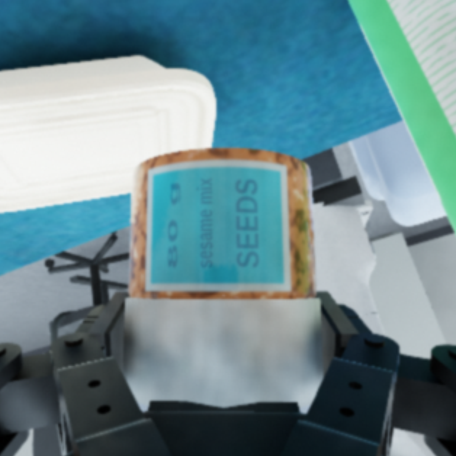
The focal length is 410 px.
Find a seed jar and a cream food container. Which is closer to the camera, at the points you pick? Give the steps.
Seed jar: pixel (265, 222), depth: about 11.6 cm
Cream food container: pixel (138, 114), depth: about 24.6 cm
Comparison: 11.6 < 24.6
Closer: seed jar
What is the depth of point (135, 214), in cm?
13.1
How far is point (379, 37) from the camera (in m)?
0.202
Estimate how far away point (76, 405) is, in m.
0.075
